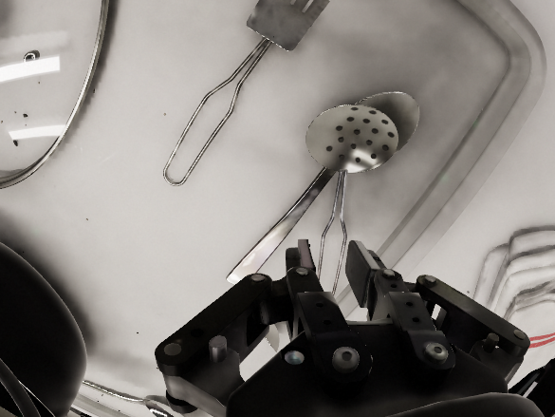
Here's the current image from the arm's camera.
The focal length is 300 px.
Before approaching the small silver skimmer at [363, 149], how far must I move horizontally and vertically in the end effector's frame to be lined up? 1.9 centimetres to the right, 6.0 centimetres up.
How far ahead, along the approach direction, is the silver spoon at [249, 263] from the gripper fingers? 3.2 centimetres.
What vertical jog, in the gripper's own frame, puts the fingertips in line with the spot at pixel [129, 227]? 0.4 centimetres up.
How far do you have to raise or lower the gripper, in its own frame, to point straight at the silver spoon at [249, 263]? 2.2 centimetres down.
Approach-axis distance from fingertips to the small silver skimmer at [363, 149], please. 1.3 centimetres.
